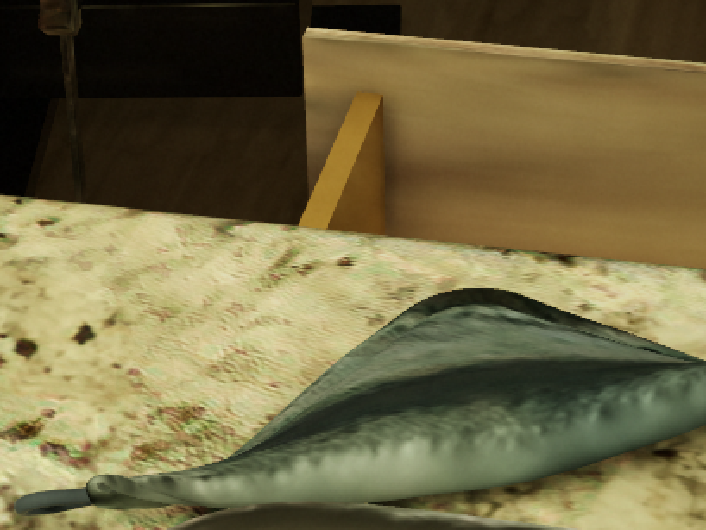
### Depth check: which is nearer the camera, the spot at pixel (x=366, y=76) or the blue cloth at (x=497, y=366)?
blue cloth at (x=497, y=366)

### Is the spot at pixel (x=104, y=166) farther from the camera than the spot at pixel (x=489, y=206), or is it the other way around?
spot at pixel (x=104, y=166)

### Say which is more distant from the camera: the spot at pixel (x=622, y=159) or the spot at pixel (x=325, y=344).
spot at pixel (x=622, y=159)

